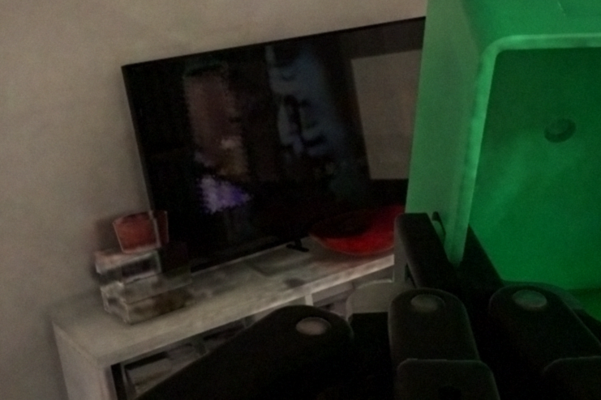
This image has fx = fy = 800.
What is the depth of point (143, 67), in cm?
208.4
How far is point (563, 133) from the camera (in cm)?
19.9
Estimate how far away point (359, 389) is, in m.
0.115
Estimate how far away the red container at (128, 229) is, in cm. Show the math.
Actual size ≈ 12.4 cm
Edge pixels: (117, 237), (167, 227)
Apparent size = √((167 - 117)² + (237 - 227)²) = 51 px
Distance from the camera = focal length × actual size / apparent size = 800 × 12.4 / 51 = 194.5 cm
